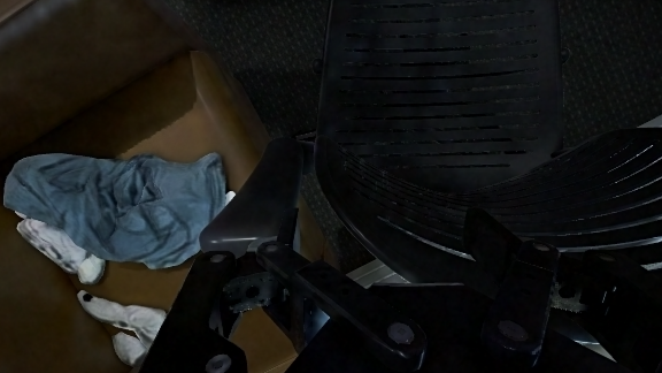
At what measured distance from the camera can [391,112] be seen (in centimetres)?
63.1

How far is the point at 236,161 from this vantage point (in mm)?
632

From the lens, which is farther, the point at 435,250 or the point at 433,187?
the point at 433,187

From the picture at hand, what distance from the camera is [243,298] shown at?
0.348 feet

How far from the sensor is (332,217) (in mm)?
1093

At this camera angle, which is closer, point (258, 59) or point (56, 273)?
point (56, 273)

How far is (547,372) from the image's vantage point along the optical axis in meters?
0.067

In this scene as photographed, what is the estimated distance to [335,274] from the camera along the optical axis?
89 mm

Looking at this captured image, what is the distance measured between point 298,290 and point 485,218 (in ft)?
0.323

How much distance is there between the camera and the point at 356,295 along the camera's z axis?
0.080m

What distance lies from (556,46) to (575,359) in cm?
68.7

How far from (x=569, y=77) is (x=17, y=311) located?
1.592 m

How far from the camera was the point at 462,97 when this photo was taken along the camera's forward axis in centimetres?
63.0

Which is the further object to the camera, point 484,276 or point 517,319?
point 484,276

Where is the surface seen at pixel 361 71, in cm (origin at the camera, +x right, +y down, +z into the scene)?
(5.9, -22.6, 60.2)

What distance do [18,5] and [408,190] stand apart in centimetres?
53.6

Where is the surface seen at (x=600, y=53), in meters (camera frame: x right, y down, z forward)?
(0.892, -0.440, 1.036)
